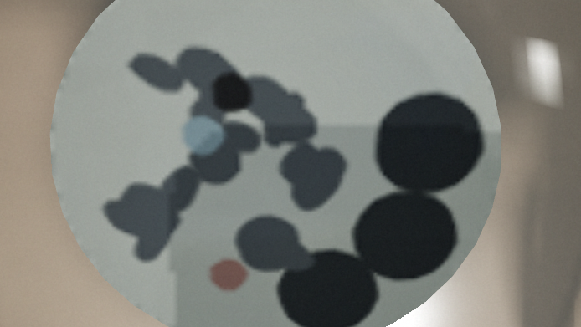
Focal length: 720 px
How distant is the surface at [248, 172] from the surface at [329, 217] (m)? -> 0.008 m
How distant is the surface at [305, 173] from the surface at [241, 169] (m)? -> 0.005 m
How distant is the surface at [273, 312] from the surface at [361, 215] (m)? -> 0.013 m
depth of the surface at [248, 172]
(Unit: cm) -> It's roughly 6.1 cm from the lens.
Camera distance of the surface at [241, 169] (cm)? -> Its depth is about 6.1 cm.
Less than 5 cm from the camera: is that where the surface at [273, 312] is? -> no
